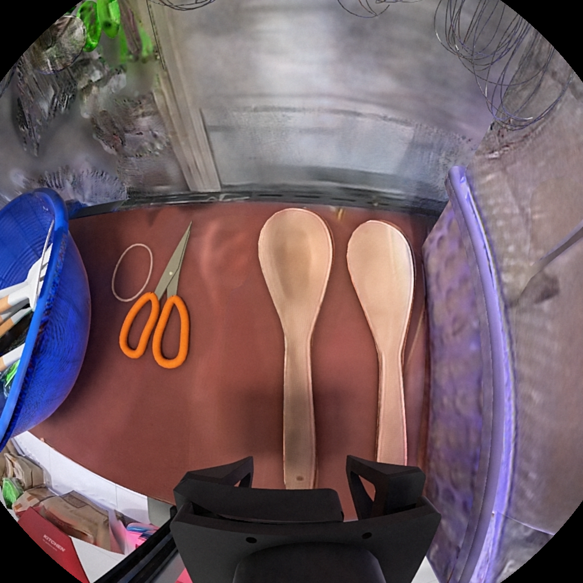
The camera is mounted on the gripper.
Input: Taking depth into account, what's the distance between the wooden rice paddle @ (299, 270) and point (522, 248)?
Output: 0.217 meters
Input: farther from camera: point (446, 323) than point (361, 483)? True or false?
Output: true
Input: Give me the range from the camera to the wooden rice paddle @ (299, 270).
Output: 0.273 meters
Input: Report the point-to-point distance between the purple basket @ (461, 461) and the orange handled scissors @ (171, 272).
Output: 0.339 meters
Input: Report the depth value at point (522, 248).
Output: 0.112 meters
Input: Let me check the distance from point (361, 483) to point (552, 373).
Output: 0.137 meters
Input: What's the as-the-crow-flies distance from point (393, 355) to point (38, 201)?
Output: 0.478 meters
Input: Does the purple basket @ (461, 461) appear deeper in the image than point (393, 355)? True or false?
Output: false
